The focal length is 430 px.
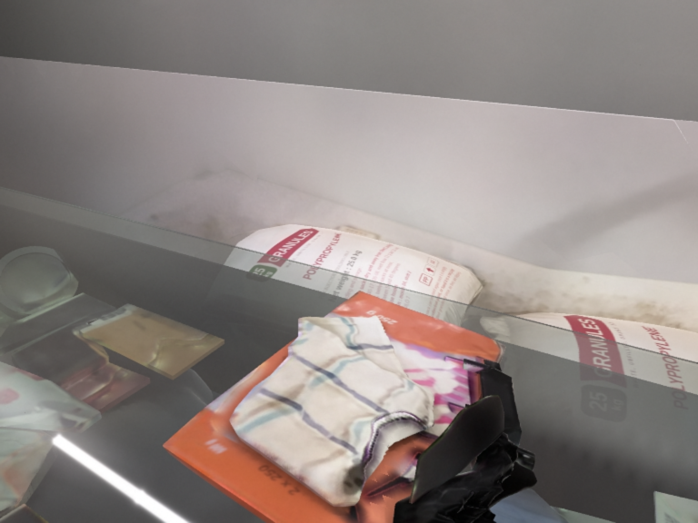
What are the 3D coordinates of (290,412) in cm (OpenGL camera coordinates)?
(-5.3, -13.6, -38.9)

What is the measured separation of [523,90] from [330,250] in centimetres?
72.6

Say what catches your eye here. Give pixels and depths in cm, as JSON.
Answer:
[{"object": "checked cloth", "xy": [301, 431], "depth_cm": 37.3}]

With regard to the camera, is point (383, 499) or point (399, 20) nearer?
point (383, 499)

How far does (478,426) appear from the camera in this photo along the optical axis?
0.34 meters

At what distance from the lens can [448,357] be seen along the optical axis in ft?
1.67

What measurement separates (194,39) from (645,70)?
143.9 centimetres

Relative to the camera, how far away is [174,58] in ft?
5.42

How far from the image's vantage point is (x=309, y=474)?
34.0 centimetres

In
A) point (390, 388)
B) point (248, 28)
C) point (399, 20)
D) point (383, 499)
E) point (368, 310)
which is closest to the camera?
point (383, 499)

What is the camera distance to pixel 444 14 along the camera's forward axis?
1221mm

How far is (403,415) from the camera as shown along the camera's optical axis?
404 millimetres

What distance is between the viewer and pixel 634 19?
1.06 metres

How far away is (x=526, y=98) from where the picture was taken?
121.9 centimetres

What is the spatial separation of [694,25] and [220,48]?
139.6 centimetres

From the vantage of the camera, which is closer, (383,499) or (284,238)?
(383,499)

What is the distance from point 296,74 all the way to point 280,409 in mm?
1333

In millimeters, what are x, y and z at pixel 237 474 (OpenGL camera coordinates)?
(-89, -171, -349)
